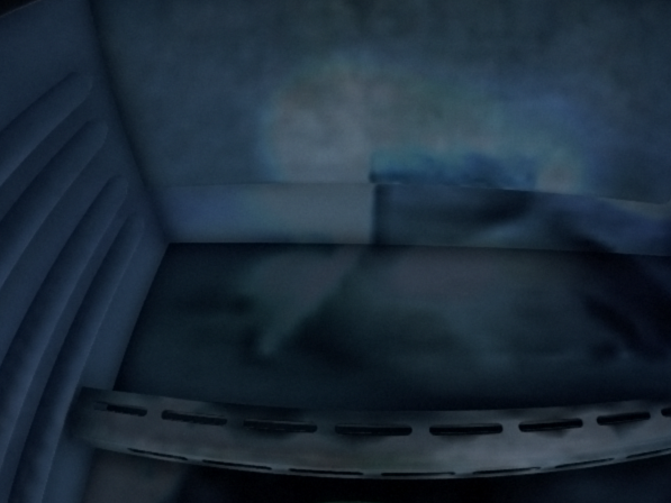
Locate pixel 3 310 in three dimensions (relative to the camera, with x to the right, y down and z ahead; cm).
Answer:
(-8.5, 1.3, 8.6)

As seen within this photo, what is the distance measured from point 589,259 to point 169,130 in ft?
0.594

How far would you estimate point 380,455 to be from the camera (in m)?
0.099

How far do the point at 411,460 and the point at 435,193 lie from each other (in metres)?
0.099

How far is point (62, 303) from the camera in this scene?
105mm

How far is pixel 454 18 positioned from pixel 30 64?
12.1 centimetres

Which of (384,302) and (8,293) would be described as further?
(384,302)

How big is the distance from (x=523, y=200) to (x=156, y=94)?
14.2 cm

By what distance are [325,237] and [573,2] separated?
0.424ft

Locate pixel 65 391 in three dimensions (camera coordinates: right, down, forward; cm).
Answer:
(-7.8, 3.8, 10.2)

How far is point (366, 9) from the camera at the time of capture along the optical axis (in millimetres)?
114

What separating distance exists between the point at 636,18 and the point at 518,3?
4.2 cm

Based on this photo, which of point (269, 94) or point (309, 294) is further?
point (309, 294)

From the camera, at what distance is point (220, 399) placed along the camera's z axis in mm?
130

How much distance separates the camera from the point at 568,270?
0.165 m

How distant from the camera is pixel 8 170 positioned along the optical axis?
0.084 metres

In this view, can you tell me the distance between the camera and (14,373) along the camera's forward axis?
83 mm

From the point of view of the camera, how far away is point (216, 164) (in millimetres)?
155

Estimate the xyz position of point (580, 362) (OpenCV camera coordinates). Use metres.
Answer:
(0.087, 0.038, 0.132)

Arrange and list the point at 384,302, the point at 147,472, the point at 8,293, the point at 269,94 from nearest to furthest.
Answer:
the point at 8,293 → the point at 147,472 → the point at 269,94 → the point at 384,302

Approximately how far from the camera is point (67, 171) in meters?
0.108

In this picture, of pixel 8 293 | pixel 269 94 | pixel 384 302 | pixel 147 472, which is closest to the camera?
pixel 8 293
